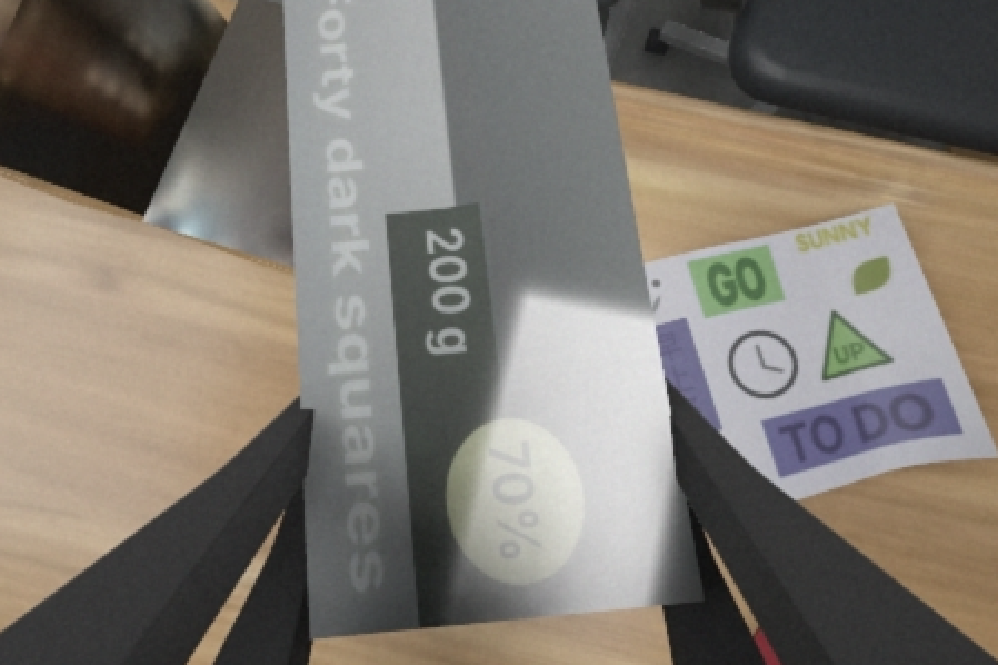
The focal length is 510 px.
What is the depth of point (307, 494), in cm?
8.5
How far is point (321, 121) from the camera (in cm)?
10.0
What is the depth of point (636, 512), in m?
0.084
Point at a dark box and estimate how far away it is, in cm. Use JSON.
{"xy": [436, 61], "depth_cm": 10.1}
